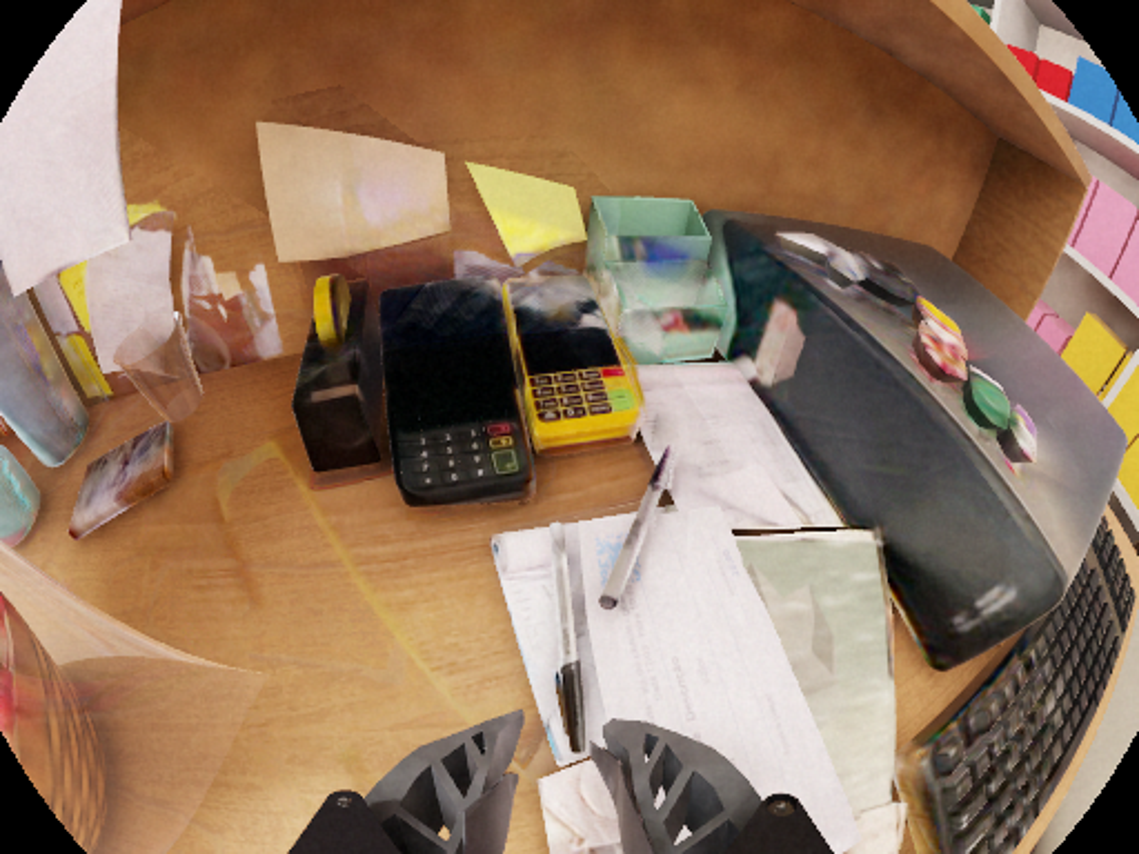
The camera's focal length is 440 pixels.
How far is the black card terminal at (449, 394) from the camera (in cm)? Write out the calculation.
Real size ≈ 7.9 cm
Endpoints: (385, 403), (517, 386)
Size in pixels = √((517 − 385)² + (403 − 386)²) = 133 px
Depth = focal length × real size / size in pixels = 440 × 7.9 / 133 = 26.1 cm
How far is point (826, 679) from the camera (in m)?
0.165
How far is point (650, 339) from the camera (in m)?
0.323
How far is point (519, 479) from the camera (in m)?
0.230
